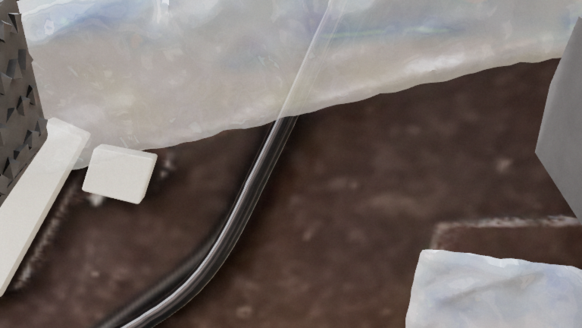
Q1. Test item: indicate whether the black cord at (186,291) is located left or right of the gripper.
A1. Left

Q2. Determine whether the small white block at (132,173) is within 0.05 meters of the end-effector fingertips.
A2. Nope

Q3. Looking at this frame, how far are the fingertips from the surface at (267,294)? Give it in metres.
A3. 0.119 meters

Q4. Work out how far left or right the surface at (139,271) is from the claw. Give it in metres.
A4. Left by 0.052 meters

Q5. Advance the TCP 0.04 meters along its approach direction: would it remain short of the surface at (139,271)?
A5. Yep

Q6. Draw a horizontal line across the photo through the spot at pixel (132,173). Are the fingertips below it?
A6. Nope

